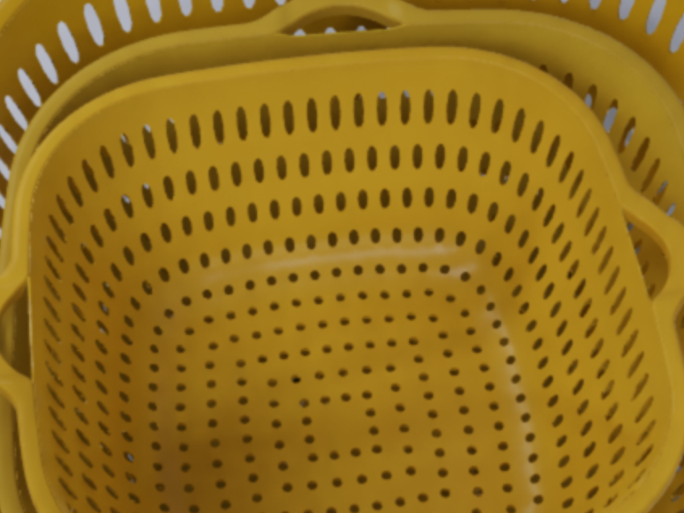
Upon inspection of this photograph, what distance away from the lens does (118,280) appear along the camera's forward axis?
0.39 m

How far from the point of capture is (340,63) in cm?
36.7

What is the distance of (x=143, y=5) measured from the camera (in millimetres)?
390

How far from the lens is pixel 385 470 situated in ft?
1.20

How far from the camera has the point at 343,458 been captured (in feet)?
1.20

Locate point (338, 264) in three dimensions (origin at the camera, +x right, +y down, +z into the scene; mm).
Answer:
(-1, 2, 398)

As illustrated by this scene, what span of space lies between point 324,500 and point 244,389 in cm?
3.8

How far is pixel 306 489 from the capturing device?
1.185ft

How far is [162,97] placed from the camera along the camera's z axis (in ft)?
1.19

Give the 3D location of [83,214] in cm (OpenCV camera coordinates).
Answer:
(-6.2, -1.0, 36.5)

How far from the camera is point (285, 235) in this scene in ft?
1.29

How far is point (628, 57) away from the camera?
36.5 cm

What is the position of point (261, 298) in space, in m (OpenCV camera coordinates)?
(-0.021, 0.011, 0.395)
